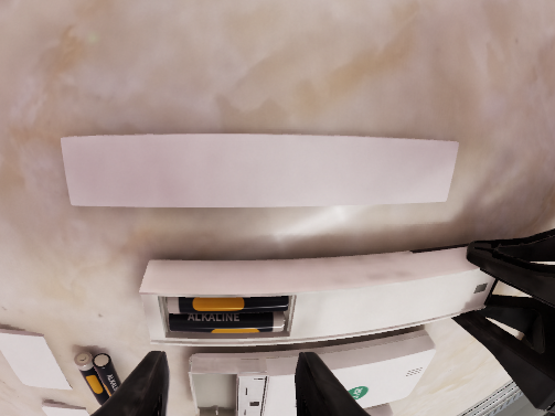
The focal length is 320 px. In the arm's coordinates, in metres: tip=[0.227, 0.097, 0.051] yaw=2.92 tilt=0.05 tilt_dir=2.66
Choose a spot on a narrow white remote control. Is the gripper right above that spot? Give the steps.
Narrow white remote control: at (390, 278)
Where the gripper would land: (230, 321)
Error right in the picture ~ 0.060 m
Error up in the picture ~ 0.016 m
Picture right, in the arm's axes = (cos(yaw), sin(yaw)) = (cos(2.92), sin(2.92)) = (-0.976, 0.220)
Picture up, in the arm's axes = (-sin(yaw), cos(yaw)) = (-0.220, -0.976)
Move = error right * picture right + error up * picture up = 0.060 * (-0.976, 0.220) + 0.016 * (-0.220, -0.976) = (-0.062, -0.002) m
Target = tip + move = (0.227, 0.097) + (-0.062, -0.002) = (0.165, 0.095) m
Distance to move = sqrt((-0.062)**2 + (-0.002)**2) = 0.062 m
Lined up (within 0.02 m)? 0.062 >= 0.02, so no
